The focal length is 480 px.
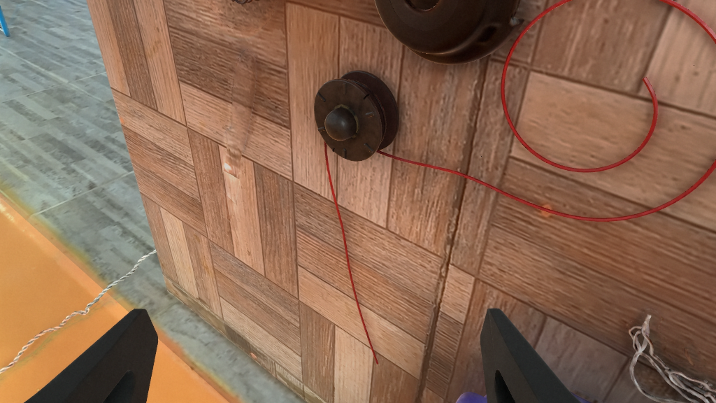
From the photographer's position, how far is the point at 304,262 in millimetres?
468

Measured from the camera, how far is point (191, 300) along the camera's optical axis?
71.2 cm

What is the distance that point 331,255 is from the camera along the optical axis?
17.10 inches

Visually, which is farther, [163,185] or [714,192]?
[163,185]

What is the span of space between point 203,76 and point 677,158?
368 mm

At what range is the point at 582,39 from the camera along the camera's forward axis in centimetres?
22.6

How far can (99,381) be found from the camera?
10.4cm

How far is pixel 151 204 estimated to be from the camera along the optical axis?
2.115ft

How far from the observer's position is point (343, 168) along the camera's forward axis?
0.371 meters

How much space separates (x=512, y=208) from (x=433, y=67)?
9.6 cm

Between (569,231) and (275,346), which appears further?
(275,346)

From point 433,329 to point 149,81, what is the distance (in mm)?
374

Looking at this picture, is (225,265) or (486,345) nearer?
(486,345)

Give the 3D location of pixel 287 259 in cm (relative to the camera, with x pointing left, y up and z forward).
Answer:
(7.1, -5.9, 48.7)

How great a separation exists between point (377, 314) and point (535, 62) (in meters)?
0.262

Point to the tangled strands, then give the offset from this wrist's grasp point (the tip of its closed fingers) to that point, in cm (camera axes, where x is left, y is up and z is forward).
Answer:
[675, 378], offset (-18.4, -6.4, 13.3)

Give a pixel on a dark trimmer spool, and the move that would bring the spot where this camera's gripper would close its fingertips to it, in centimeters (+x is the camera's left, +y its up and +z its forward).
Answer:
[372, 117], offset (-2.0, 8.4, 16.8)

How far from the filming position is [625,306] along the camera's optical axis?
27.4 centimetres

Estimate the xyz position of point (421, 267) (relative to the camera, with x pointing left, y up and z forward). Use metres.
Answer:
(-0.048, -0.050, 0.367)
